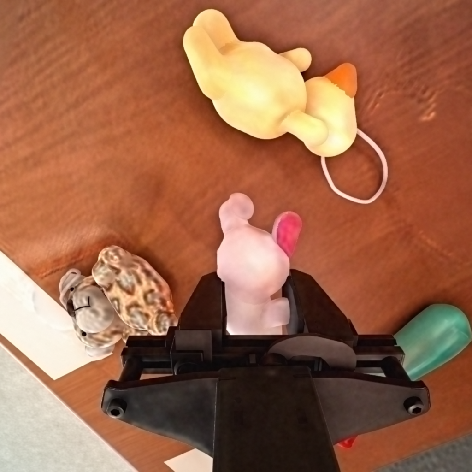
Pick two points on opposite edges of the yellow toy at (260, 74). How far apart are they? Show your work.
Actual span ≈ 10.5 cm
Opposite edges: (188, 28), (383, 153)
Span in pixels = sqrt((383 - 188)^2 + (153 - 28)^2) = 232 px
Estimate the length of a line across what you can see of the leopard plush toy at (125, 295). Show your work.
Actual span ≈ 5.4 cm
Opposite edges: (72, 320), (163, 278)
Span in pixels = sqrt((163 - 72)^2 + (320 - 278)^2) = 100 px
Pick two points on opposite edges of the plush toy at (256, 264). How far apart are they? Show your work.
Actual span ≈ 3.2 cm
Opposite edges: (217, 263), (289, 266)
Span in pixels = sqrt((289 - 217)^2 + (266 - 263)^2) = 72 px
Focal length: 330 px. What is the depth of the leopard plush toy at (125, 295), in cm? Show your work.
Distance from the camera = focal length * actual span / span in pixels = 330 * 5.4 / 100 = 17.8 cm
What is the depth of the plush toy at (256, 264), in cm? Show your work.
Distance from the camera = focal length * actual span / span in pixels = 330 * 3.2 / 72 = 14.7 cm
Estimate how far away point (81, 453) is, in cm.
120.5
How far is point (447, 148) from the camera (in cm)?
17.0
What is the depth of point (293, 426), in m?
0.08
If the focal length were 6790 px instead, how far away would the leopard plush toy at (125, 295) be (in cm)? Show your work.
Distance from the camera = focal length * actual span / span in pixels = 6790 * 5.4 / 100 = 366.7 cm
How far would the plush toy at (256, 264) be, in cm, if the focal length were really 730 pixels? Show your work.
Distance from the camera = focal length * actual span / span in pixels = 730 * 3.2 / 72 = 32.4 cm
